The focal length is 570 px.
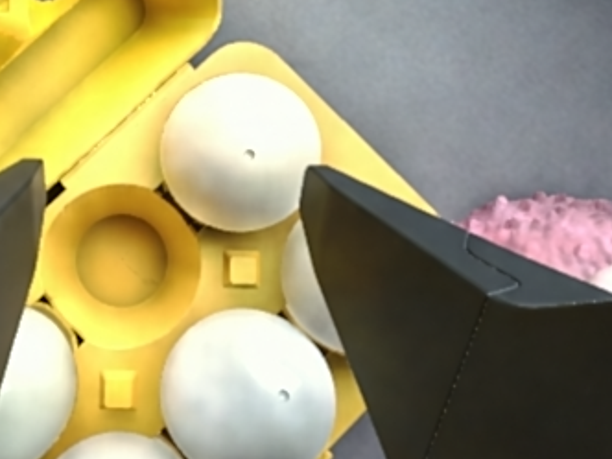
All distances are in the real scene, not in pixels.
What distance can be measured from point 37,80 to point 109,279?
2.54 inches

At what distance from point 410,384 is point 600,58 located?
17.0 centimetres

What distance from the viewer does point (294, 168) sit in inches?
5.13

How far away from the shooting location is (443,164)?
20.1cm

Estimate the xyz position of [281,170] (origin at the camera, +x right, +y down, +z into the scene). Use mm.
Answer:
(-8, -13, 128)

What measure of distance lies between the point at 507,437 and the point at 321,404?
64 mm

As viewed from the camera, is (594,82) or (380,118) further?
(594,82)

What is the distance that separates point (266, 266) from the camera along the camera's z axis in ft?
0.502

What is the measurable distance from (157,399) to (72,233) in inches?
2.04

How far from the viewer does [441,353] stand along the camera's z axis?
8.0 cm

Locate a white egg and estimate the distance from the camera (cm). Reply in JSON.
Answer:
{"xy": [260, 432], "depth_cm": 12.4}

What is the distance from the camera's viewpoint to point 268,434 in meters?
0.124

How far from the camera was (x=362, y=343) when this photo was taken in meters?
0.098

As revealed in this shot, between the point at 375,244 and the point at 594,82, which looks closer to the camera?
the point at 375,244

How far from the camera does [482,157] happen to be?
20.5cm

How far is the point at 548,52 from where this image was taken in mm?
213

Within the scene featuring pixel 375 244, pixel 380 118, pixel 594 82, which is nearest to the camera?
pixel 375 244

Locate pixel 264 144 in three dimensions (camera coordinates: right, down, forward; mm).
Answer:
(-11, -18, 124)
